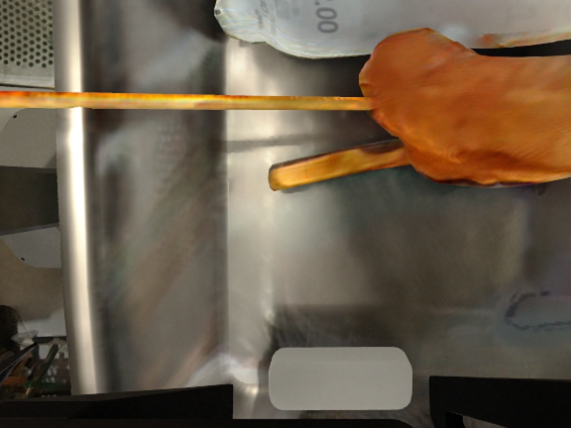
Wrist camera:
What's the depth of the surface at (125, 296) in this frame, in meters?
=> about 0.100 m
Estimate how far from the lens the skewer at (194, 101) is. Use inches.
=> about 3.5 in
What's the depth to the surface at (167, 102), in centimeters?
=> about 8.9 cm
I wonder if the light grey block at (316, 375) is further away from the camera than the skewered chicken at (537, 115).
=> yep
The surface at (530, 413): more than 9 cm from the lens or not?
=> nope
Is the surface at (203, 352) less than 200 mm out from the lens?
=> yep
